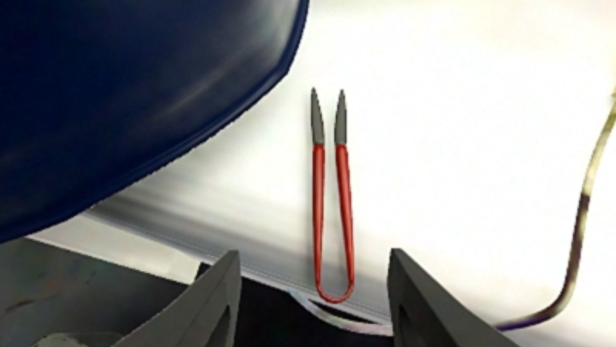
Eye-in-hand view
end effector lateral offset to pixel x=199, y=47 (inches): left by 1.4
pixel x=199, y=47 above/below tool axis (wrist cam) (inches): up by 2.3
jaw tips to the red handled thread snips @ x=318, y=190 forward along the approach axis (inches): 2.3
